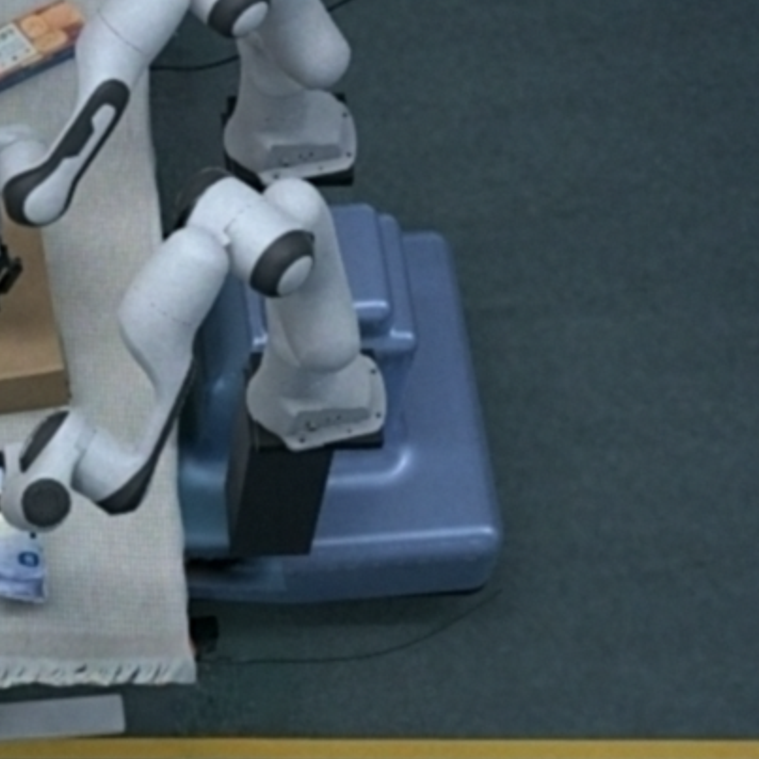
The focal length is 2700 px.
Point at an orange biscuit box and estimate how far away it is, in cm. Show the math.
Pixel: (19, 59)
Opposite edges: (15, 18), (41, 72)
Apparent size = √((41 − 15)² + (72 − 18)²) = 60 px
Physical size ≈ 10.4 cm
Distance = focal length × physical size ÷ apparent size = 2700 × 10.4 ÷ 60 = 468.0 cm
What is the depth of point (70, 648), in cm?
418.8
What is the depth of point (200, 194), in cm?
375.3
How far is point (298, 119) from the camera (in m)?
4.465
